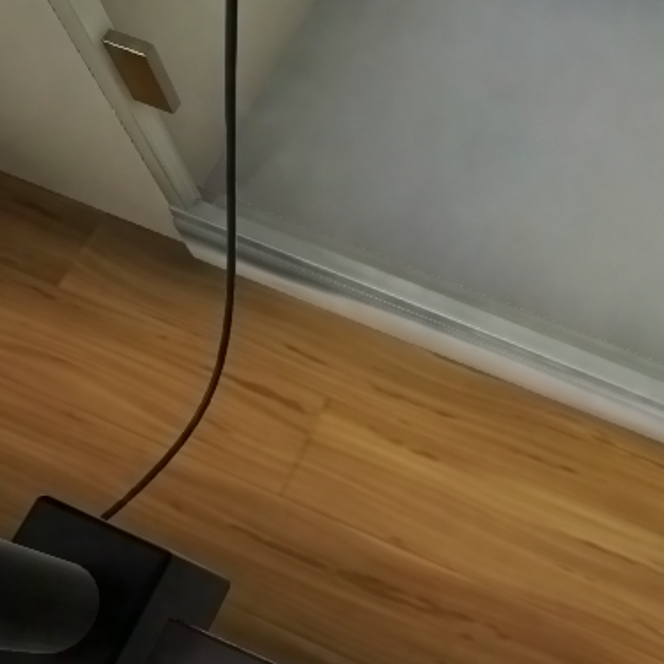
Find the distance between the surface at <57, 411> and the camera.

about 1222 mm

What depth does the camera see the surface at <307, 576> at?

about 1071 mm

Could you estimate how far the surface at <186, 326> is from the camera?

about 1249 mm

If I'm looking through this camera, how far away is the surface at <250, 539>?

about 1103 mm

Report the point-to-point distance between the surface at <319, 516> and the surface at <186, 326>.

about 348 mm

